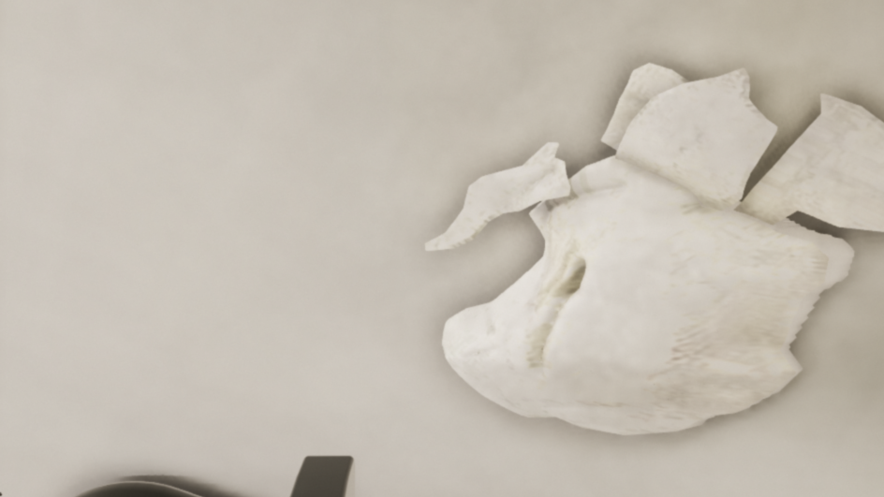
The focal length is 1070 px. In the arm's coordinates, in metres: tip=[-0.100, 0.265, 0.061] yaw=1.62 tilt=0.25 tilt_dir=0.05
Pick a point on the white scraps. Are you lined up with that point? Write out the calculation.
White scraps: at (688, 320)
Going straight down, the gripper lands at: (606, 337)
Gap right in the image ≈ 0.017 m
Gap up in the image ≈ -0.001 m
Image right, in the arm's axes = (cos(yaw), sin(yaw)) = (cos(1.62), sin(1.62)) = (-0.049, 0.999)
Image up, in the arm's axes = (-sin(yaw), cos(yaw)) = (-0.999, -0.049)
Move = gap right × image right + gap up × image up = 0.017 × (-0.049, 0.999) + (-0.001) × (-0.999, -0.049) = (0.000, 0.017) m
Goal = tip + move = (-0.100, 0.265) + (0.000, 0.017) = (-0.100, 0.282) m
Length of the move = √(0.000² + 0.017²) = 0.017 m
Lined up (within 0.02 m)? 0.017 < 0.02, so yes
